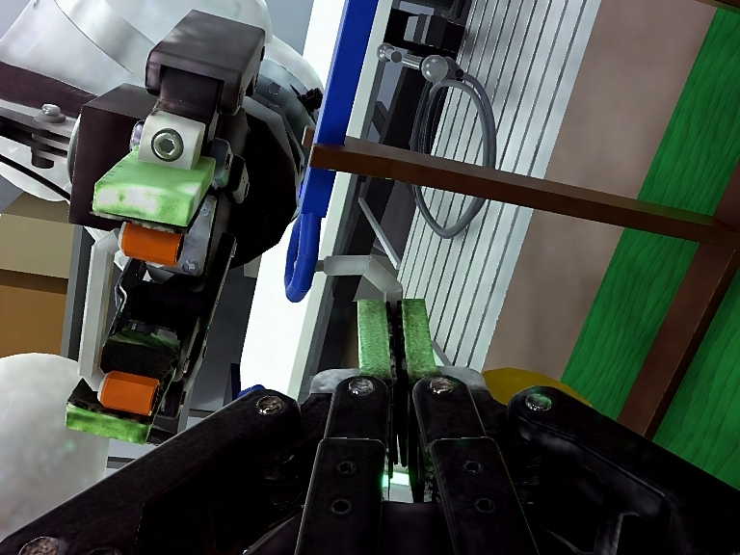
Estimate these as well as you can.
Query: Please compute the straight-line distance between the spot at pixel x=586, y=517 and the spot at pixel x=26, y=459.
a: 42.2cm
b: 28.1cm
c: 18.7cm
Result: a
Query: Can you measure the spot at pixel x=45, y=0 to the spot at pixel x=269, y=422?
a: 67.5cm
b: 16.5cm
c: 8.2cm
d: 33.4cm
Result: d
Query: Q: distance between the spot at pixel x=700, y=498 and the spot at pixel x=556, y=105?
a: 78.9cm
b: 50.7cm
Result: b
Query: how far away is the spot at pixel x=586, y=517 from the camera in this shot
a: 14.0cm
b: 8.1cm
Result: a
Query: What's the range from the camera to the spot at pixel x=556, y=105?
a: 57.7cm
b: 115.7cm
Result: a
